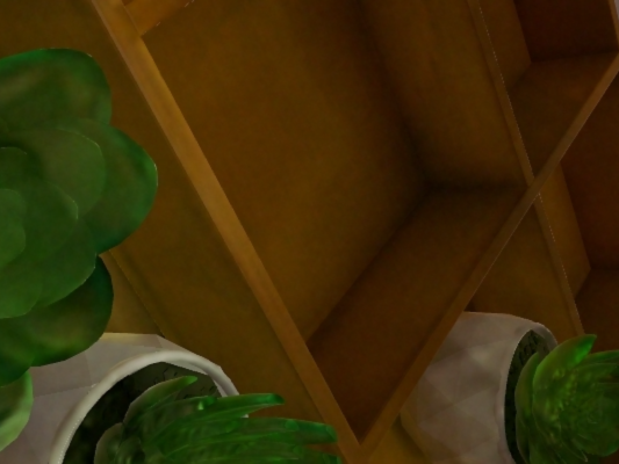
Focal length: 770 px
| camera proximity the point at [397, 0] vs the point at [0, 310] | point at [0, 310] |
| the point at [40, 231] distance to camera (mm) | 122 |
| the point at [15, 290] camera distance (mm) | 122 |
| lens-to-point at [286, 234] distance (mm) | 254 |
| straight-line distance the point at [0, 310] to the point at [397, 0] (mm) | 196 |
